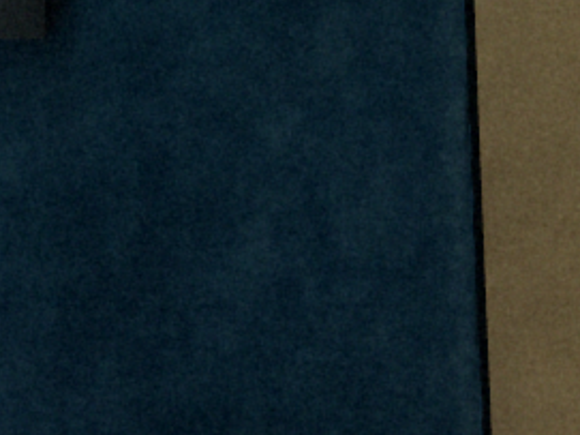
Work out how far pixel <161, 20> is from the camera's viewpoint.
59.8 cm
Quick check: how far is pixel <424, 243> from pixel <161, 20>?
16.9 cm
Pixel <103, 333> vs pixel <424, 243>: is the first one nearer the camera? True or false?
False
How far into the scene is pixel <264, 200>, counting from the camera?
58.0 cm
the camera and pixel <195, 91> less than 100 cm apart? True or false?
True
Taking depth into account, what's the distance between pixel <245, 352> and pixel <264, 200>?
7.3 cm
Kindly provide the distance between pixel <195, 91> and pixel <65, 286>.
12.6 cm
